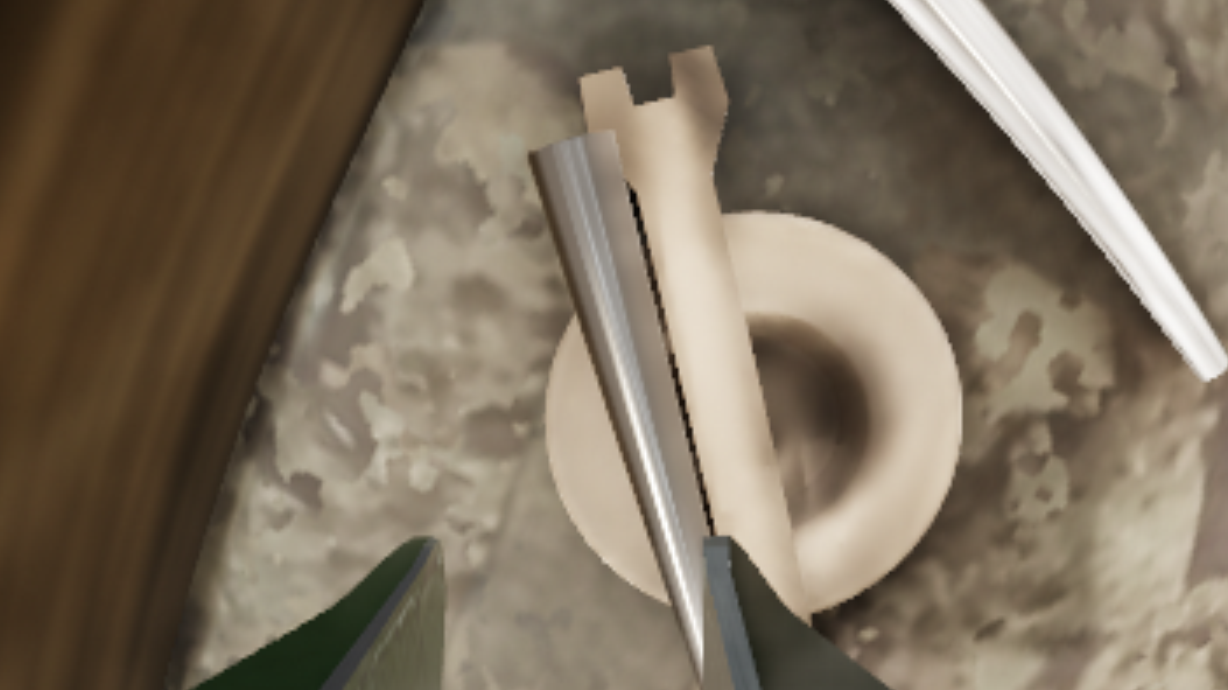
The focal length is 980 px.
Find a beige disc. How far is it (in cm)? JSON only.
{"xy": [879, 362], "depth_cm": 23.0}
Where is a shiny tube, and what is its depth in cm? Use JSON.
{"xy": [655, 429], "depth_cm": 22.0}
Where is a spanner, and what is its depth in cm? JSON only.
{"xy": [711, 337], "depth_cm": 23.0}
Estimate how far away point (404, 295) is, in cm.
24.9
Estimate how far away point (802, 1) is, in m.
0.23
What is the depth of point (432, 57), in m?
0.24
